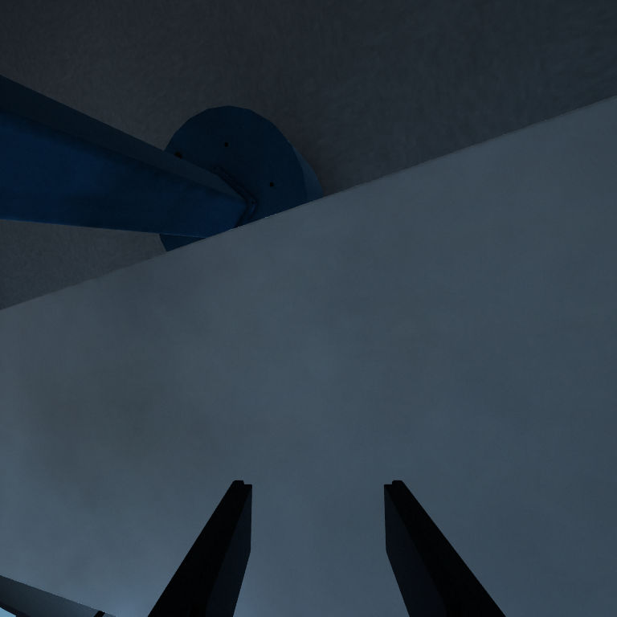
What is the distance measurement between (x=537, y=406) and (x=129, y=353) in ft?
1.586

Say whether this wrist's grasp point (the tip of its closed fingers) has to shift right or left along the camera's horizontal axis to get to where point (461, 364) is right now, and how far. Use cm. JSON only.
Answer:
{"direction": "right", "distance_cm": 13.8}

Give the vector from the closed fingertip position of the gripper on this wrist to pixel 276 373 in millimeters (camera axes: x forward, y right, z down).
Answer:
(203, -41, 2)

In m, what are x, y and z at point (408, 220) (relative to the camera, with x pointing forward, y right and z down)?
(0.217, 0.088, -0.077)

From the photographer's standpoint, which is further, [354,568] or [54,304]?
[54,304]

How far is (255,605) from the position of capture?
393mm

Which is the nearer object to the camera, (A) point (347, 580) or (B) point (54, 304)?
(A) point (347, 580)

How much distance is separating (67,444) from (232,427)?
15.18 inches

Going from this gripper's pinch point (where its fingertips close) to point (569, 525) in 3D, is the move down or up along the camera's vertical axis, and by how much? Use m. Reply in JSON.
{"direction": "down", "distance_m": 0.128}

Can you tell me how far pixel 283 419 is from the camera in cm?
30.2

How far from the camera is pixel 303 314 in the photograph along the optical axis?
10.45 inches

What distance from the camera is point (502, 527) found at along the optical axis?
0.816 feet

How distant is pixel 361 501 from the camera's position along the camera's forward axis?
0.292 meters

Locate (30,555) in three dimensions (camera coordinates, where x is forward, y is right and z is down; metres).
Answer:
(0.620, -0.696, 0.620)

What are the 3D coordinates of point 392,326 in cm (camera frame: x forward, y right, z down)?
(24.0, 8.2, 1.8)

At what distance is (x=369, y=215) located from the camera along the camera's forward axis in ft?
0.741

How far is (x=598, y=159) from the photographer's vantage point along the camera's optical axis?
174 millimetres

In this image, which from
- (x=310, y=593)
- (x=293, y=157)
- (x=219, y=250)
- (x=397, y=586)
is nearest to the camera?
(x=219, y=250)

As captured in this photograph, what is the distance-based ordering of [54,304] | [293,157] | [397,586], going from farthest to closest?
[293,157] → [54,304] → [397,586]

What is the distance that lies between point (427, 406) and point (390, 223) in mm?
181

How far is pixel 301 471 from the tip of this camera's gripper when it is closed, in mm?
258

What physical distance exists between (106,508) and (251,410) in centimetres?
42.5

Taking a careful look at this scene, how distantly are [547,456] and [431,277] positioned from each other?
19.3 centimetres

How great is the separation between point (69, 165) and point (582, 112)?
21.63 inches

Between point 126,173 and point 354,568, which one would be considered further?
point 126,173

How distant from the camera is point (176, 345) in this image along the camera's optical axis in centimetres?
32.9

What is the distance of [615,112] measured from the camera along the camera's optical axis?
0.548 feet
